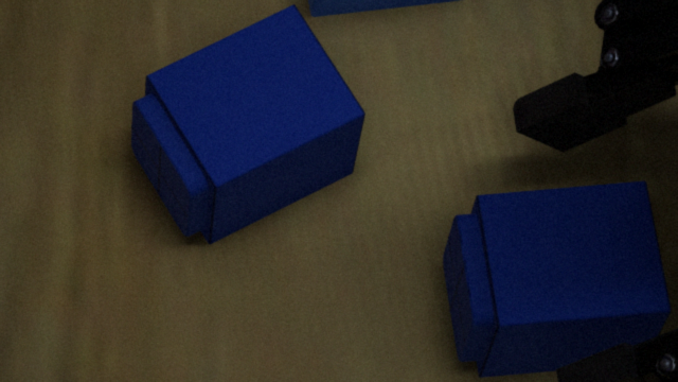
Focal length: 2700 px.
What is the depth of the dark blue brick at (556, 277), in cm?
61.3
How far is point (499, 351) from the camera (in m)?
0.594
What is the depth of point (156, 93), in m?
0.597
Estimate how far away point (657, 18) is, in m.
0.587
